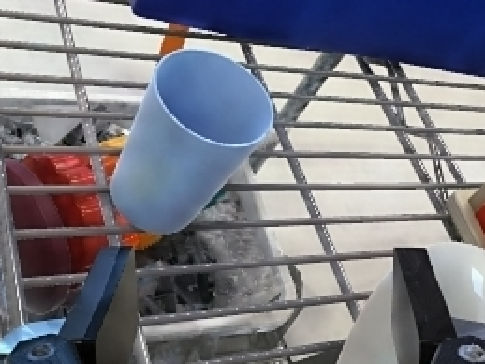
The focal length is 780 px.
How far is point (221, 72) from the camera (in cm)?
31.6
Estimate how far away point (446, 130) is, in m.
0.47
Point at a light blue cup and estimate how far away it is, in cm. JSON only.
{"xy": [180, 177], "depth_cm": 29.0}
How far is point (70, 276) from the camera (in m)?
0.29
